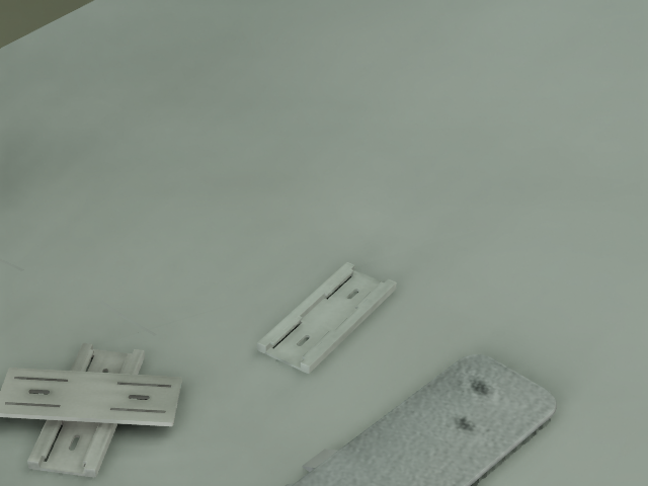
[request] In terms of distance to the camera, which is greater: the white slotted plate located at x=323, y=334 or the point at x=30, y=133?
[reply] point at x=30, y=133
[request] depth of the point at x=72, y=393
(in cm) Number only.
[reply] 80.6
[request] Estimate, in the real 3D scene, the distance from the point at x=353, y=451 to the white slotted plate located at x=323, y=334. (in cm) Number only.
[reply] 11.3
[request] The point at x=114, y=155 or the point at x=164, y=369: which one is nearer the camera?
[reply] point at x=164, y=369
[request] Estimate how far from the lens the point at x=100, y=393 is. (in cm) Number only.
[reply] 80.6
